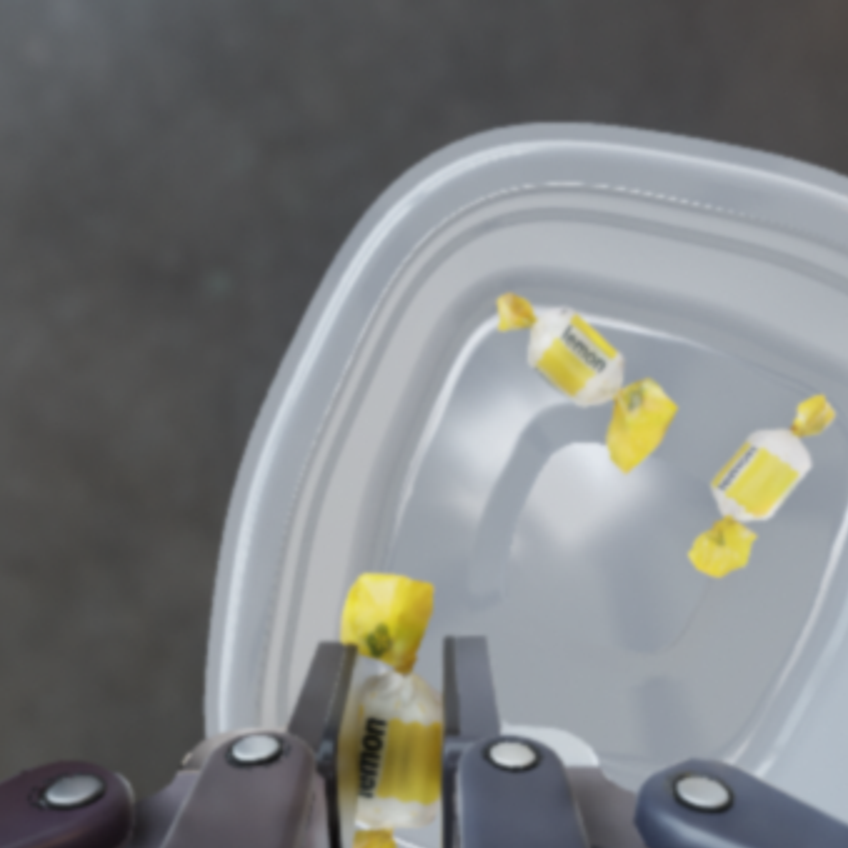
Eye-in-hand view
Aligning the TCP with the sweet @ (761,476) requires a shift to the right.
The gripper's vertical error to the sweet @ (761,476), expressed in its own frame, is twenty-five millimetres up.
